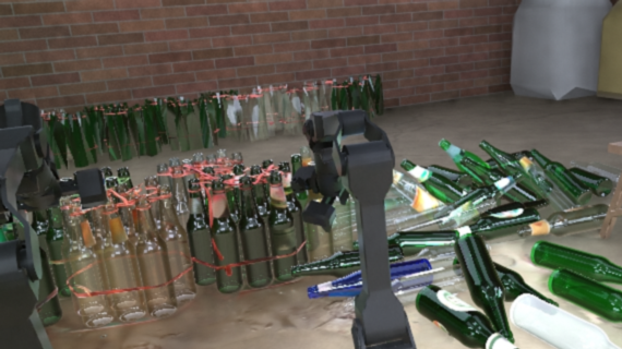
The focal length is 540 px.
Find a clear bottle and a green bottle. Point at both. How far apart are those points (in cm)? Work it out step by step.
Clear bottle: pixel (552, 319), depth ≈ 92.2 cm
Green bottle: pixel (614, 305), depth ≈ 97.7 cm
Offset in the image plane ≈ 13.4 cm
Depth offset = 97.7 − 92.2 = 5.5 cm
Distance = √(offset in the image plane² + depth offset²) = √(13.4² + 5.5²) = 14.5 cm
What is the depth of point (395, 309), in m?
0.834
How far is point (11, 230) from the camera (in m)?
1.135
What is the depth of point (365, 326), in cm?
82.3
